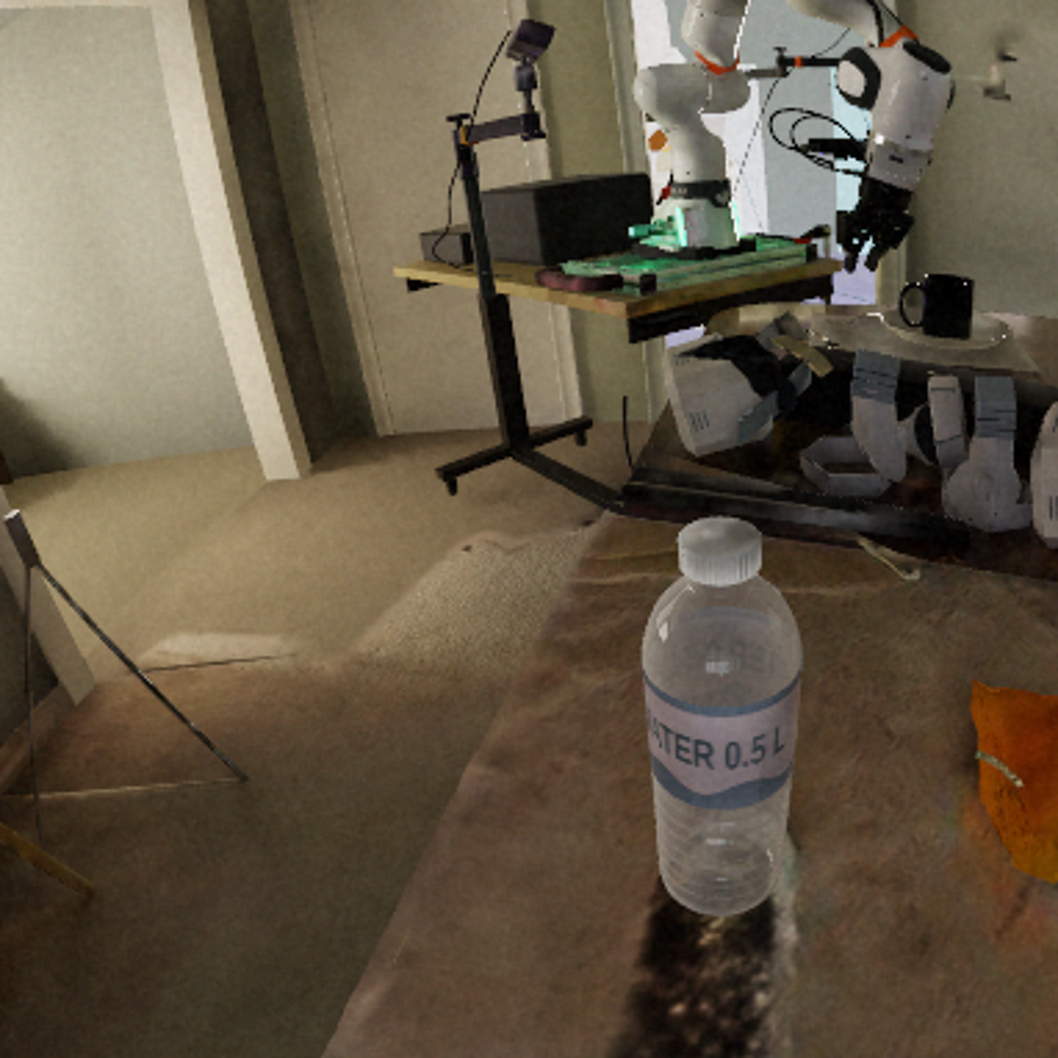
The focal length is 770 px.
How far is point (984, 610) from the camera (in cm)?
51.3
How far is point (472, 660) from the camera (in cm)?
186.2
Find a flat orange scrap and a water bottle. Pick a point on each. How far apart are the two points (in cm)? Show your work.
Flat orange scrap: at (1051, 763), depth ≈ 36.6 cm
Water bottle: at (699, 632), depth ≈ 26.3 cm
Offset across the image ≈ 23.6 cm
Depth offset = 36.6 − 26.3 = 10.3 cm
Distance = √(offset across the image² + depth offset²) = √(23.6² + 10.3²) = 25.7 cm
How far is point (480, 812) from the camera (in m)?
0.425
